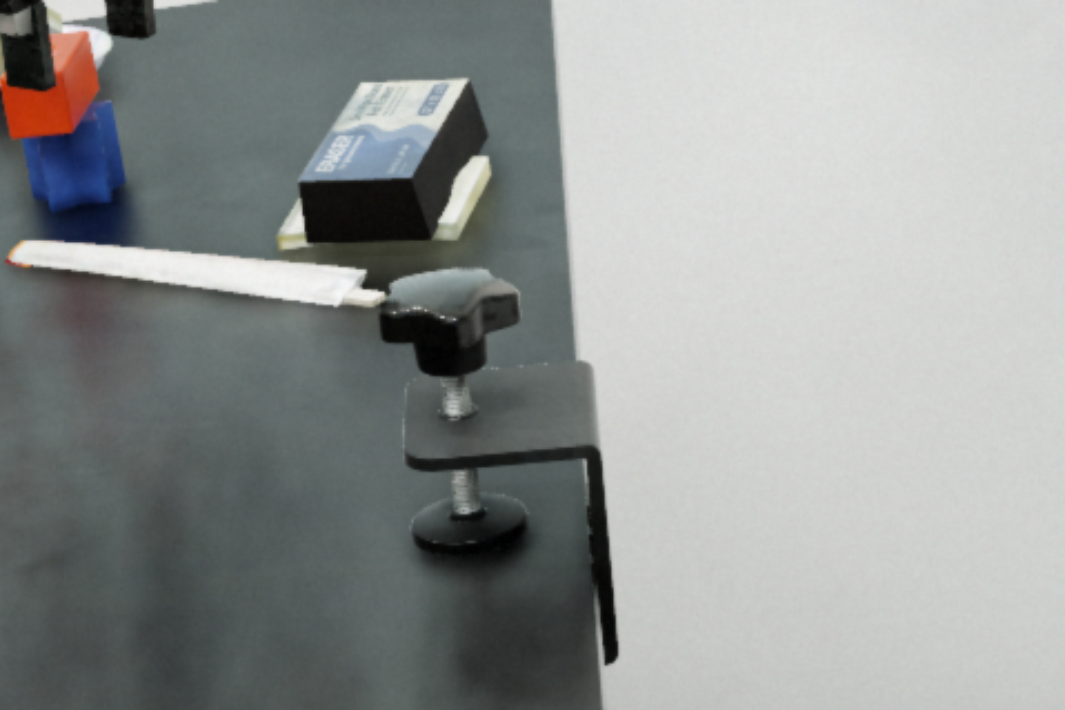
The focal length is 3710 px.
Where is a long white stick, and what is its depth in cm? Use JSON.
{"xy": [279, 286], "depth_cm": 154.5}
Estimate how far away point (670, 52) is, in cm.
230.3
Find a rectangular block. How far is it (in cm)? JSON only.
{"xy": [372, 190], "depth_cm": 155.6}
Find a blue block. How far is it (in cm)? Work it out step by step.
Location: (54, 168)
Endpoints: (27, 165), (119, 149)
Size in pixels = sqrt((119 - 27)^2 + (165 - 149)^2) = 93 px
Physical size ≈ 4.3 cm
Depth = focal length * physical size / size in pixels = 3710 * 4.3 / 93 = 171.5 cm
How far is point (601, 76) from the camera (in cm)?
233.0
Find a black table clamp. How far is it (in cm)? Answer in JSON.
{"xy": [539, 403], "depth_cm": 128.6}
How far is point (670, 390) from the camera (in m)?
2.41
